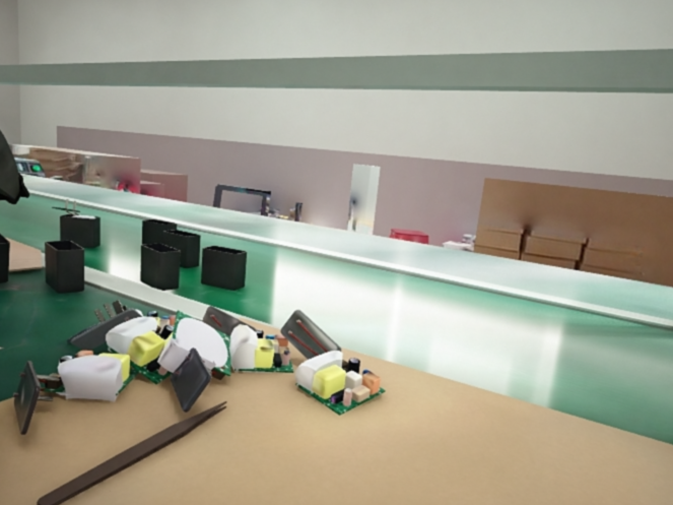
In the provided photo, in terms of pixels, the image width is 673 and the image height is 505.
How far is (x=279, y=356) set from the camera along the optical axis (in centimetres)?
39.4

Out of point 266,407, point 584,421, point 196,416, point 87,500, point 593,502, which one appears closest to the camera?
point 87,500

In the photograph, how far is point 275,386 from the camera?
35.7cm

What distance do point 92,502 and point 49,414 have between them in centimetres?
9.4

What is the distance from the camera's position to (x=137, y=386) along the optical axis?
13.29 inches

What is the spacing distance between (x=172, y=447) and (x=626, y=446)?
0.30 meters

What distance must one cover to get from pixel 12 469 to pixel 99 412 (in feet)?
0.20

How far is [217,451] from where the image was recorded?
273 millimetres

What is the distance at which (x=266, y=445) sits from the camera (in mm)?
283

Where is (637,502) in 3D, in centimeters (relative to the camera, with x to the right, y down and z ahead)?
(16.9, 14.0, 26.4)

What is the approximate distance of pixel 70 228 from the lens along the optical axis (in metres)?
0.79

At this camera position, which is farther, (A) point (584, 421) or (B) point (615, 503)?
(A) point (584, 421)

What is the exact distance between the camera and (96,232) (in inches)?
31.57

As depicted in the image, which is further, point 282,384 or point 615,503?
point 282,384

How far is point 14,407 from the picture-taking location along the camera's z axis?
297 mm

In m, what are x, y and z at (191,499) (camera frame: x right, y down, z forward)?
(-0.071, 0.122, 0.234)

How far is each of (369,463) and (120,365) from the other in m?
0.18
